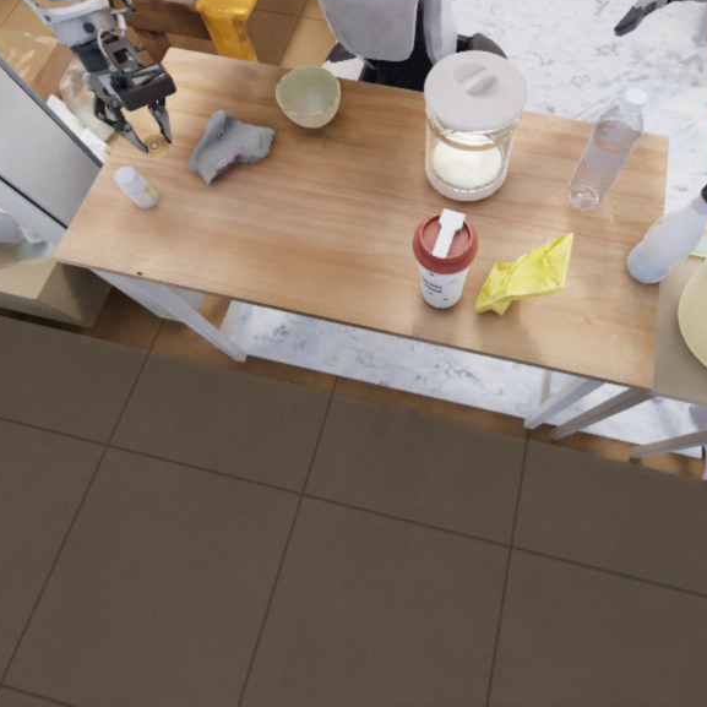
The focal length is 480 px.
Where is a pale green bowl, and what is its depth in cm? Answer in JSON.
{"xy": [303, 102], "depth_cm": 91.2}
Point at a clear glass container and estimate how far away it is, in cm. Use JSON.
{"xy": [463, 164], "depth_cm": 76.0}
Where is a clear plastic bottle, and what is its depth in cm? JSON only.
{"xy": [592, 172], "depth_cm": 74.8}
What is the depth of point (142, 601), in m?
1.283
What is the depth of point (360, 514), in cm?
135.8
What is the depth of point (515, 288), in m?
0.671
